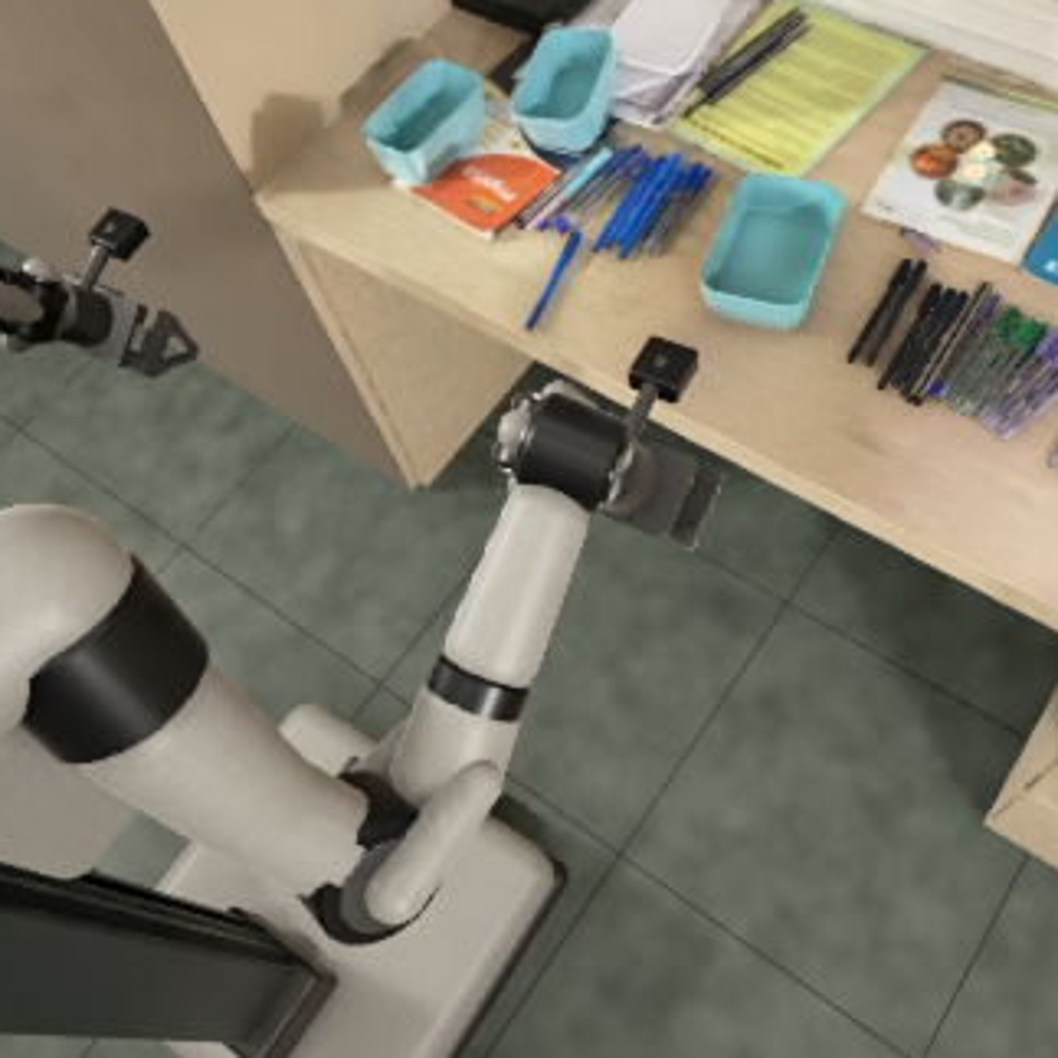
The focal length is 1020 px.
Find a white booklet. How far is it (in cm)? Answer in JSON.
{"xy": [961, 175], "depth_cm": 115.2}
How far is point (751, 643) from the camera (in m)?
1.71
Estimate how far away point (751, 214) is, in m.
1.16
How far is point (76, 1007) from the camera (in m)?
0.89
